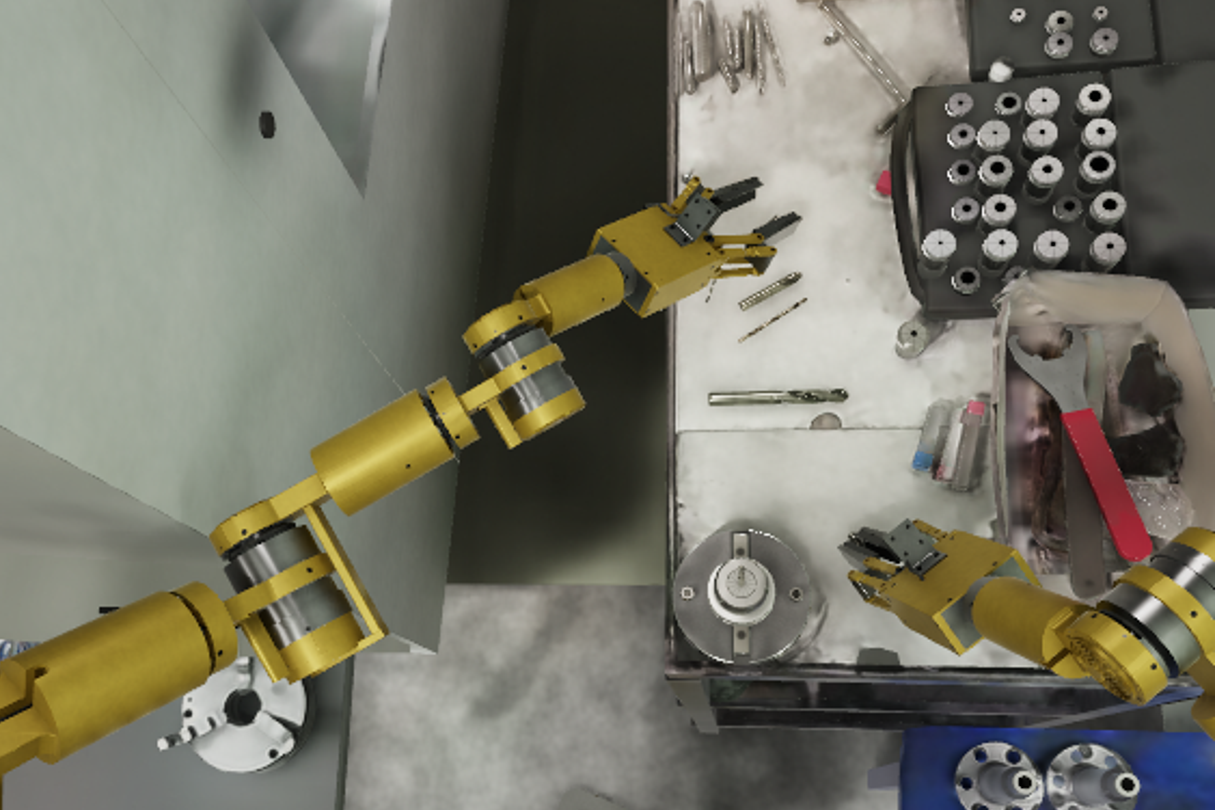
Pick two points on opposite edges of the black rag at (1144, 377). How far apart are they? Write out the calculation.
Real size: about 5.8 cm
Edge pixels: (1124, 370), (1181, 390)
Size in pixels = sqrt((1181 - 1124)^2 + (390 - 370)^2) = 60 px
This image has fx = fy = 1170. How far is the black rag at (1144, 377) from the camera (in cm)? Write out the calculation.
Depth = focal length * real size / size in pixels = 1170 * 5.8 / 60 = 113.1 cm
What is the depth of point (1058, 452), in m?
1.122
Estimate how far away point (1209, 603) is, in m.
0.708
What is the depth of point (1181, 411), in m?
1.077
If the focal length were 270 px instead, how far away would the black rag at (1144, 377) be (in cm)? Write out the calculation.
Depth = focal length * real size / size in pixels = 270 * 5.8 / 60 = 26.1 cm
